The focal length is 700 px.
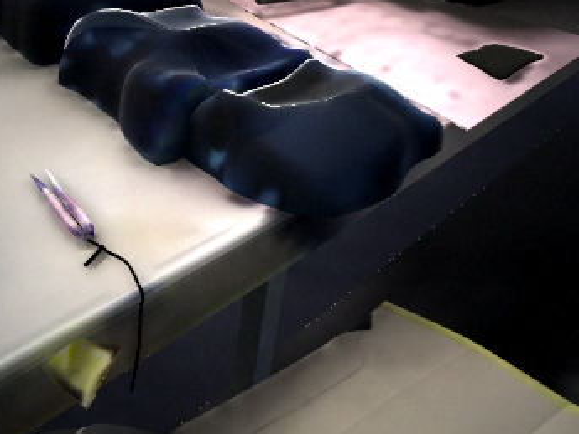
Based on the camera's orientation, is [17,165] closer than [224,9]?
Yes

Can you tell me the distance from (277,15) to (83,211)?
0.592 meters

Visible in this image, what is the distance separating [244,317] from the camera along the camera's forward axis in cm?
102.7

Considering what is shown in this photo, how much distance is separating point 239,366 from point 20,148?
0.543 meters

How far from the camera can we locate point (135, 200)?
2.002 feet

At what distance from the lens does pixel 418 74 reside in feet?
3.076

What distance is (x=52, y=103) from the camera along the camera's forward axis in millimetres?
738

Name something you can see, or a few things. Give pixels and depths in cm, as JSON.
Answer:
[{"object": "yellow tag", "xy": [79, 361], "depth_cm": 46.6}, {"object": "pink thread snips", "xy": [56, 208], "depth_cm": 57.2}, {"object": "pink work mat", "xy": [380, 25], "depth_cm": 108.7}]

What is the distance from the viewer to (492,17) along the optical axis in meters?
1.210

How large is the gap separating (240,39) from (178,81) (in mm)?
163

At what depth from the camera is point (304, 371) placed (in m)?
0.602

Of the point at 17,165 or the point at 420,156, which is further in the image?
the point at 420,156

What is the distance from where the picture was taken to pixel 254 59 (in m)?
0.796

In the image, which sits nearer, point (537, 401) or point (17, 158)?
point (537, 401)

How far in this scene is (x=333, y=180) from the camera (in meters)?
0.617

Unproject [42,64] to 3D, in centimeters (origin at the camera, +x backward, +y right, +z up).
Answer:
(-80.6, -28.0, 17.4)

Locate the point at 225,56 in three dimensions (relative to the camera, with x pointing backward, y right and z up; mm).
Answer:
(-776, -70, 178)

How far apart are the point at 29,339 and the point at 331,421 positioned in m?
0.236
